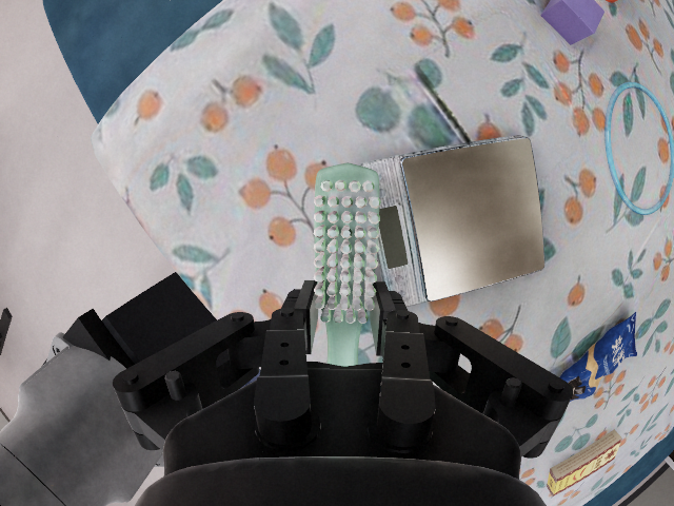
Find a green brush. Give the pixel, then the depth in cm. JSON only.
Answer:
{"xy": [358, 209], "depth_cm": 14.6}

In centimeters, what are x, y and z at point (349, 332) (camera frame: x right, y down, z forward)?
(0.6, 4.2, 16.3)

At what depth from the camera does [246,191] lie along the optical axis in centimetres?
20.9

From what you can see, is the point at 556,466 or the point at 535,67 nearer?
the point at 535,67

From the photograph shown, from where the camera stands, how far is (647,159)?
0.620ft

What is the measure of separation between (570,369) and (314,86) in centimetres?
33.6

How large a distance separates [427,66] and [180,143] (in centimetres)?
18.7

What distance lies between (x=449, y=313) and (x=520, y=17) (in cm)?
25.2

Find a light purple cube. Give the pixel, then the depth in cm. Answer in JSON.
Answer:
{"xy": [578, 14], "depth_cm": 13.6}

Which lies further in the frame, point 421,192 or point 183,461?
point 421,192

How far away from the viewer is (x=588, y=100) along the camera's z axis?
7.20 inches

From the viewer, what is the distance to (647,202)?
0.20 metres

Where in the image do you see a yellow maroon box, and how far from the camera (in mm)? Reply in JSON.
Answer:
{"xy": [565, 471], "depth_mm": 264}

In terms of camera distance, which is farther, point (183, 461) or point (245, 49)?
point (245, 49)

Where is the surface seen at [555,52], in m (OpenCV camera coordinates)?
(0.180, -0.166, 0.175)

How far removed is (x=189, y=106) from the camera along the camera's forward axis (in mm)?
196

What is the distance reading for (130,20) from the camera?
0.578 feet

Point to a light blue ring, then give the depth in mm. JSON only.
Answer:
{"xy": [655, 101], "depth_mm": 170}

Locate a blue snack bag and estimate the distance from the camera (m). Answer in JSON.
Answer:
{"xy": [610, 346], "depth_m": 0.214}

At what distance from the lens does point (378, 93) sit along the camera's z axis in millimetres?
192

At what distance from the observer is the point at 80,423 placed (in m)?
0.16

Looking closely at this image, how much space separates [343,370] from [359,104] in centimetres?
17.3
